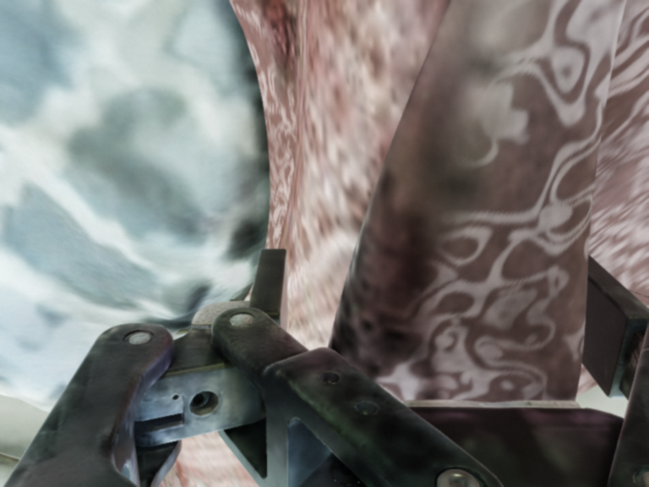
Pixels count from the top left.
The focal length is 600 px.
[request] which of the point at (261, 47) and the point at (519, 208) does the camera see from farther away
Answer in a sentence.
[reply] Comparing how far the point at (261, 47) and the point at (519, 208) are from the camera, the farther is the point at (261, 47).
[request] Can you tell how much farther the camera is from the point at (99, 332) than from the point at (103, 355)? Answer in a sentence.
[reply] The extra depth of the point at (99, 332) over the point at (103, 355) is 249 mm.
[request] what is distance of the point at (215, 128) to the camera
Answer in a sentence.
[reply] The camera sees the point at (215, 128) at a depth of 261 mm.
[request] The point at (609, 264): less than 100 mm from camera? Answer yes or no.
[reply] no
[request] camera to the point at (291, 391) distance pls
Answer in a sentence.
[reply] Judging by eye, the point at (291, 391) is 91 mm from the camera.
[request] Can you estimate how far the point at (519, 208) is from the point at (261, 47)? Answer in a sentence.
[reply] Going straight from the point at (261, 47) to the point at (519, 208) covers 173 mm.
